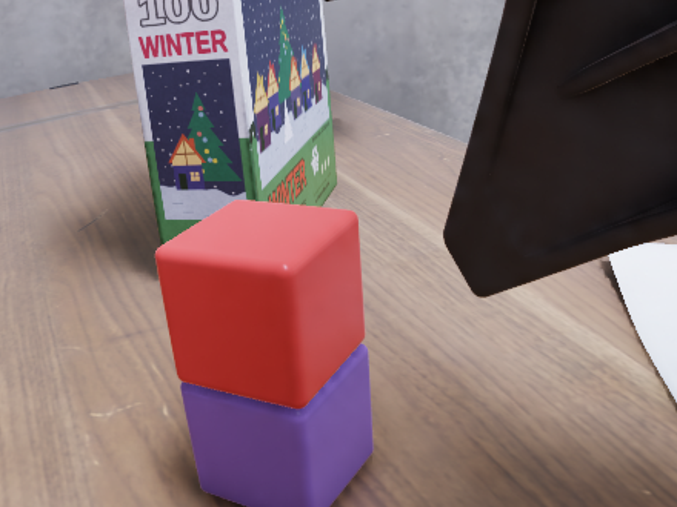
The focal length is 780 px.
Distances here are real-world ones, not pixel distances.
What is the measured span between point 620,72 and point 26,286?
1.173 ft

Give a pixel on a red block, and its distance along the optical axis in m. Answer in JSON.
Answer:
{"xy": [234, 295], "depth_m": 0.191}

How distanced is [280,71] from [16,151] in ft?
1.30

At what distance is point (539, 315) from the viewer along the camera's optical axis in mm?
323

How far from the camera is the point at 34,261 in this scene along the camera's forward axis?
41.9cm

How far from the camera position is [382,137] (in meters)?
0.60

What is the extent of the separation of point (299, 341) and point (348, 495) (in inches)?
2.56

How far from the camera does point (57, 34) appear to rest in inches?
38.25

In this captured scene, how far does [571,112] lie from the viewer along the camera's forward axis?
10.3cm

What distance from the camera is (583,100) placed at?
0.10 m

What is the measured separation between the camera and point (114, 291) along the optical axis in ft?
1.23

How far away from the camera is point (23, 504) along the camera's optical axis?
228 millimetres

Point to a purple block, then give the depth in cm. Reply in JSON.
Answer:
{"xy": [239, 467], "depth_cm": 21.7}

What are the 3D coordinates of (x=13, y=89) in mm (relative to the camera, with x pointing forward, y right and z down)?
(971, -434, -223)

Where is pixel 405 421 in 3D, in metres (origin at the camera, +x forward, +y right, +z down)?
(0.262, 0.023, 0.057)
